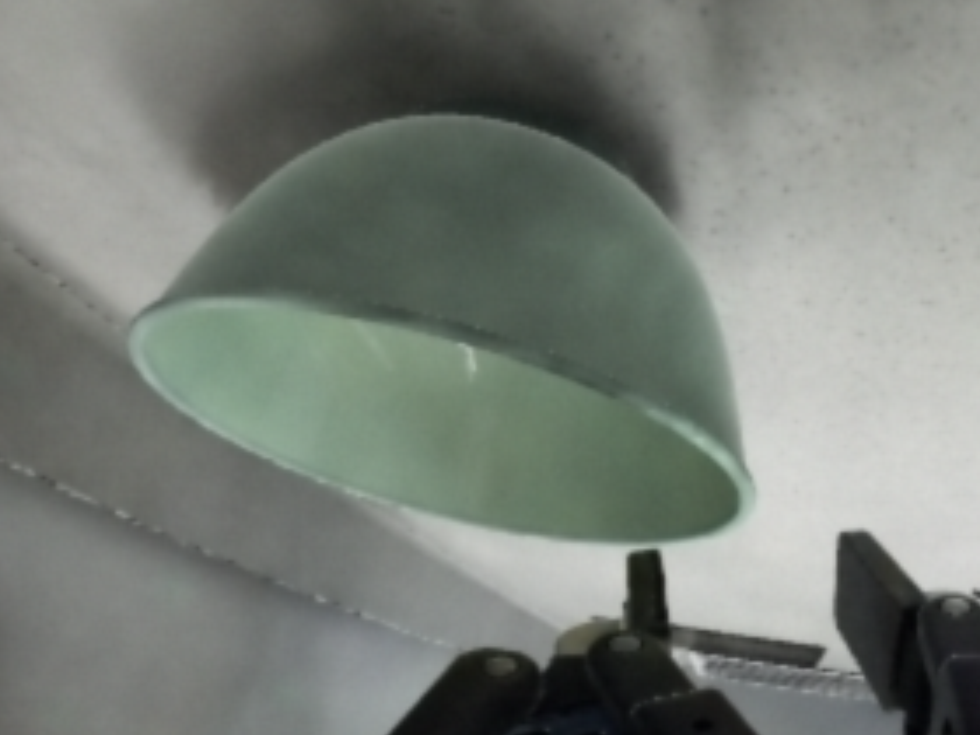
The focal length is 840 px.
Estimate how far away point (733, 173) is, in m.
0.219
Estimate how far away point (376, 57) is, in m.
0.204
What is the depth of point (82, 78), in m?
0.229
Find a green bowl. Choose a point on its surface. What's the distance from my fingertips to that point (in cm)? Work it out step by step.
Where the fingertips would meet: pixel (742, 578), depth ≈ 16.9 cm
Green bowl: pixel (484, 355), depth ≈ 29.2 cm
Forward = object depth - fingertip depth = 29.2 - 16.9 = 12.3 cm
Right of the fingertips ≈ -6.4 cm
Down from the fingertips ≈ -5.3 cm
Distance = sqrt(forward^2 + right^2 + down^2) = sqrt(12.3^2 + (-6.4)^2 + (-5.3)^2) = 14.8 cm
